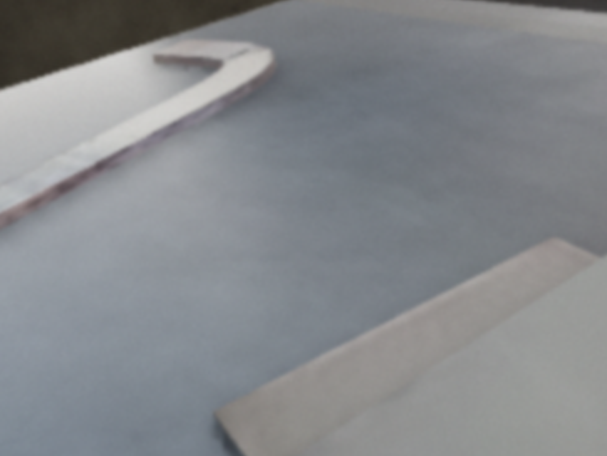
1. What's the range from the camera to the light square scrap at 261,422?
0.300 m
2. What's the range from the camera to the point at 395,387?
0.300 m
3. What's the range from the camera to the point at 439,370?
0.297 m
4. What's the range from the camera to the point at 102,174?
0.575 m
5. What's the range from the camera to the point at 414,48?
0.717 m
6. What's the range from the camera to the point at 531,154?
0.464 m
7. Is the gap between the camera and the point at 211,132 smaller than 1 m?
Yep
